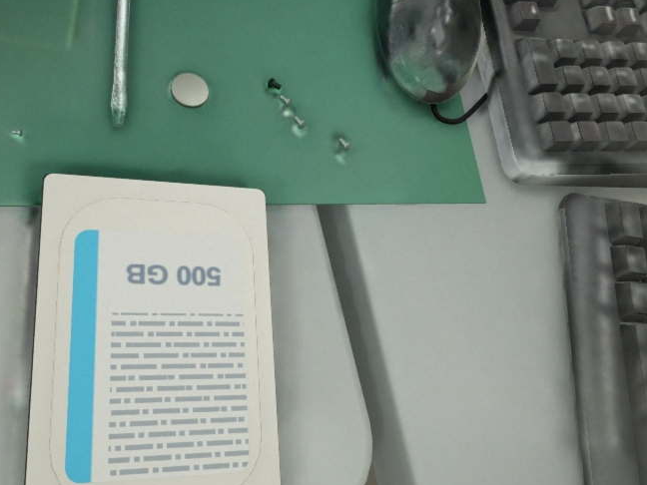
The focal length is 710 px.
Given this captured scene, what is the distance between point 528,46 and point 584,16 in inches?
2.46

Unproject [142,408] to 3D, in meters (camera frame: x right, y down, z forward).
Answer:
(-0.073, 0.067, 0.285)

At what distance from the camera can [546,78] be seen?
427 millimetres

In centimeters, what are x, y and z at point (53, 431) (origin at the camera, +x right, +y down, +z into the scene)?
(-10.3, 7.2, 27.1)

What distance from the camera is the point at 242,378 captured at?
304 millimetres

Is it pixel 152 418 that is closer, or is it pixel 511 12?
pixel 152 418

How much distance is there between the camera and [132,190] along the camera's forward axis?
1.033 feet

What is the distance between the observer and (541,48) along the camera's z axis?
43.3cm

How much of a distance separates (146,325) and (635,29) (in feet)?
1.213

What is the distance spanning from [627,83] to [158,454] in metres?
0.353

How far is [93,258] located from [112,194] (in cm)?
3.1

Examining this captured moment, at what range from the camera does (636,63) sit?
1.491 ft

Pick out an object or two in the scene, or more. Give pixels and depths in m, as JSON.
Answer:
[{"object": "silver coin battery", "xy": [183, 94], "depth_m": 0.363}, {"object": "hard drive", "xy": [160, 354], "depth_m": 0.295}, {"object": "black computer mouse", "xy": [434, 62], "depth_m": 0.402}, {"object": "long green-handled screwdriver", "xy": [119, 78], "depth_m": 0.348}]

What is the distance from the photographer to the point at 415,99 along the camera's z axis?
1.362ft

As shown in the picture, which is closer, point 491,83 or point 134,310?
point 134,310

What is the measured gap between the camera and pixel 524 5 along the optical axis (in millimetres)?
441

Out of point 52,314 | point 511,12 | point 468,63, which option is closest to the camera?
point 52,314

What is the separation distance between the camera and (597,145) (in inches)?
16.71
